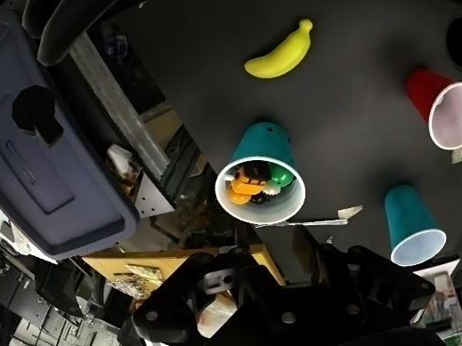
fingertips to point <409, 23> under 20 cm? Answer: no
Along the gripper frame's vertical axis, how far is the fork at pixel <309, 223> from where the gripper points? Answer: down 8.7 cm
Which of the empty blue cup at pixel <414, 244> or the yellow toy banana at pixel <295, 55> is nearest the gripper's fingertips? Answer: the yellow toy banana
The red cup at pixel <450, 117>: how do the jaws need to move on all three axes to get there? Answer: right 23.5 cm; up 11.9 cm; forward 3.2 cm
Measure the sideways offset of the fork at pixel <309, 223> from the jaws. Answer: right 12.6 cm
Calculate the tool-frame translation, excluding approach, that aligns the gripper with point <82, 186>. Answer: left 22.5 cm; up 1.9 cm
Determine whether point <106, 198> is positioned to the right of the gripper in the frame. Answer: no
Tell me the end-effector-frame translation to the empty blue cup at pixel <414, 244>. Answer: right 28.7 cm; down 8.6 cm; forward 10.7 cm
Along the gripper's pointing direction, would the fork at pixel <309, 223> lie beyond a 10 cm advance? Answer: yes
